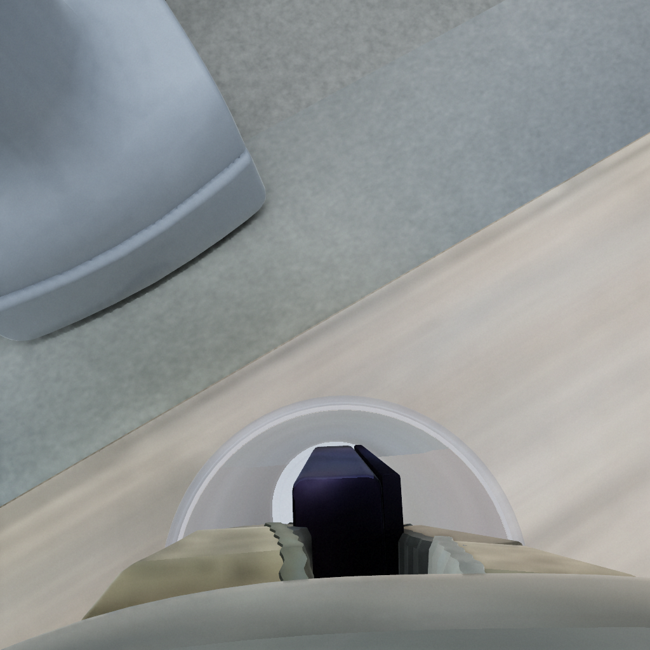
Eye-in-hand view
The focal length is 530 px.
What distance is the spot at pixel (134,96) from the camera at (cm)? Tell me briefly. The spot at pixel (134,96) appears at a camera distance of 48.6cm.
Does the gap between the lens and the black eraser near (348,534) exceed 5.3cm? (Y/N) Y
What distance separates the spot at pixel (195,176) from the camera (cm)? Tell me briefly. From the lens, the spot at pixel (195,176) is about 56.8cm away.
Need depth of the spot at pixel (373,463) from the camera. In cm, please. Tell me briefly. The spot at pixel (373,463) sits 14.4cm from the camera.
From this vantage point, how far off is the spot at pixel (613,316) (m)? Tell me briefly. In camera coordinates, the spot at pixel (613,316) has a depth of 0.273m.
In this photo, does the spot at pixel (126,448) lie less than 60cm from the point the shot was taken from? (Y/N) Y
